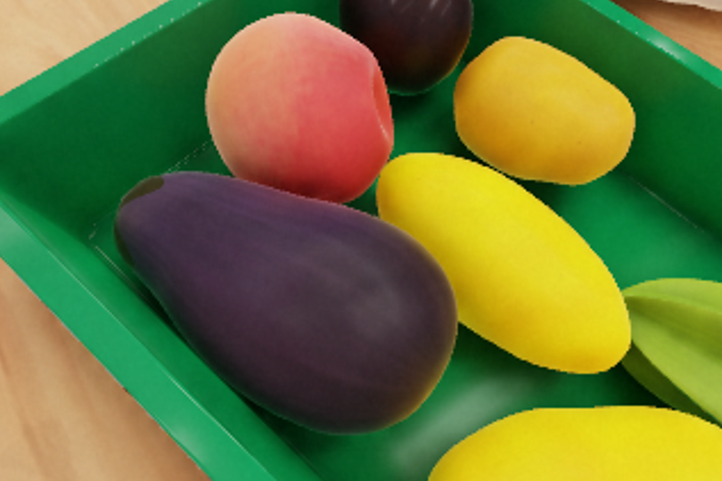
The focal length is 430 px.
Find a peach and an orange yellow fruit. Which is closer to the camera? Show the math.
Peach: pixel (320, 140), depth ~ 14.9 cm
Orange yellow fruit: pixel (531, 135), depth ~ 18.2 cm
Compare the depths: 14.9 < 18.2
Answer: peach
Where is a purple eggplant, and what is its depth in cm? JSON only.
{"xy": [288, 308], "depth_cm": 11.2}
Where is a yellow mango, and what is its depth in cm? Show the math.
Location: (543, 302)
Edges: (389, 164), (616, 363)
Apparent span = sqrt((616 - 389)**2 + (363 - 164)**2) = 302 px
Actual span ~ 11.3 cm
Distance = focal length * actual span / apparent span = 430 * 11.3 / 302 = 16.1 cm
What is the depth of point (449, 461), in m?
0.14
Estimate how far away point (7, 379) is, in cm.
17.2
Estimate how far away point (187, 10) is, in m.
0.17
